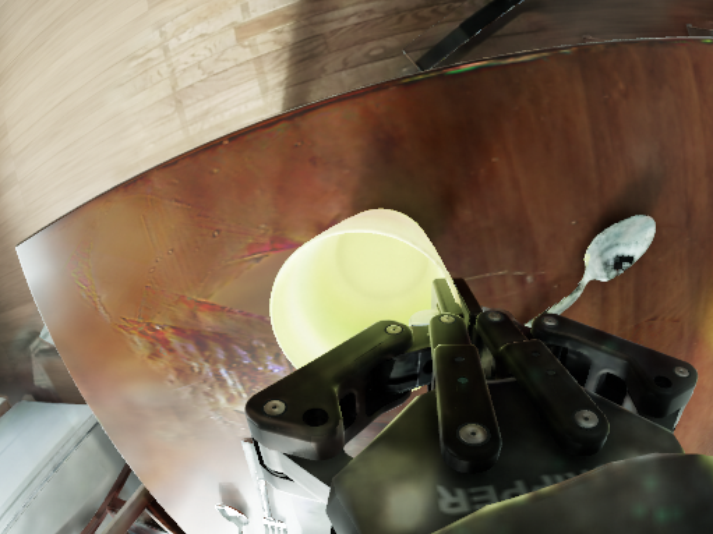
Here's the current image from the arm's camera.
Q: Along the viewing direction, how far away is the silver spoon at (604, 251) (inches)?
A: 8.2in
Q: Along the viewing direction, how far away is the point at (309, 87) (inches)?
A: 36.4in
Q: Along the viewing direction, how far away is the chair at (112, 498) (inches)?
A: 44.9in
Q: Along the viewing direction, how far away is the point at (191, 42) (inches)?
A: 36.0in
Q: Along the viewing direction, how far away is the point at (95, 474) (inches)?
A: 50.7in
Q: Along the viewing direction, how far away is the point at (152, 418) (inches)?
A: 13.1in
